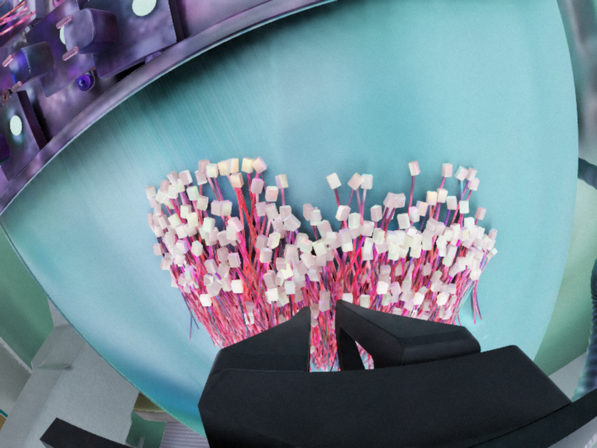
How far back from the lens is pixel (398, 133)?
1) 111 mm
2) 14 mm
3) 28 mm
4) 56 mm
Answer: 1) 111 mm
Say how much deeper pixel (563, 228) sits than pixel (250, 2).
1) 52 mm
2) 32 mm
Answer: 1) 52 mm
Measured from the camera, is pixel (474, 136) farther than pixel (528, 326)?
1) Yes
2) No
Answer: 2) No
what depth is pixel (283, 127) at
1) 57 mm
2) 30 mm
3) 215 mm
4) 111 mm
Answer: 4) 111 mm
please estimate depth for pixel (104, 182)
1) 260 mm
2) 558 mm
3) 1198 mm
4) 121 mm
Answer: 4) 121 mm
